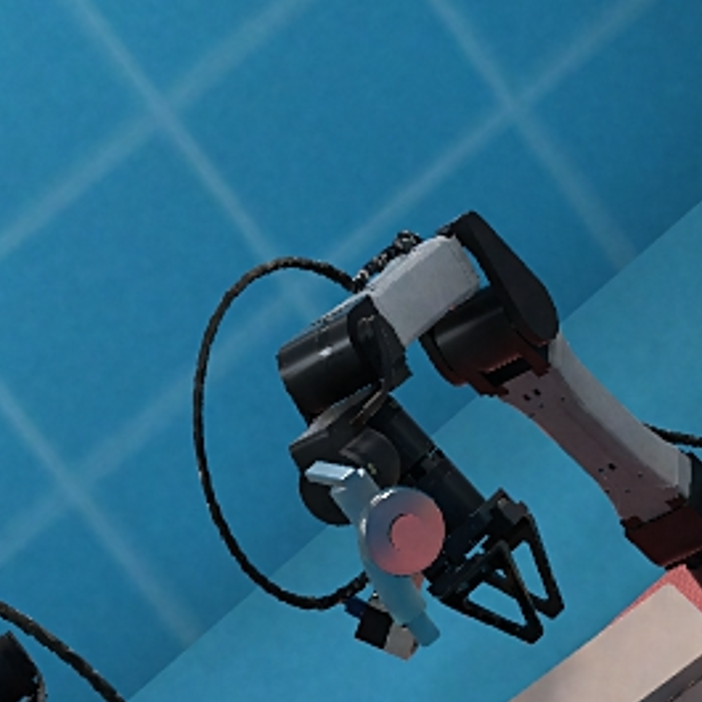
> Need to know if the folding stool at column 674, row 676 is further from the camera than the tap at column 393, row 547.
Yes
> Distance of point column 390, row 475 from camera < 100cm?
No
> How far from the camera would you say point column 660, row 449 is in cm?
322cm
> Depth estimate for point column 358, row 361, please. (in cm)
287cm
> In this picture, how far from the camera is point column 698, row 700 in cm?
277cm
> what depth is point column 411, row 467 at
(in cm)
290cm
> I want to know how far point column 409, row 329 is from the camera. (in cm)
297cm
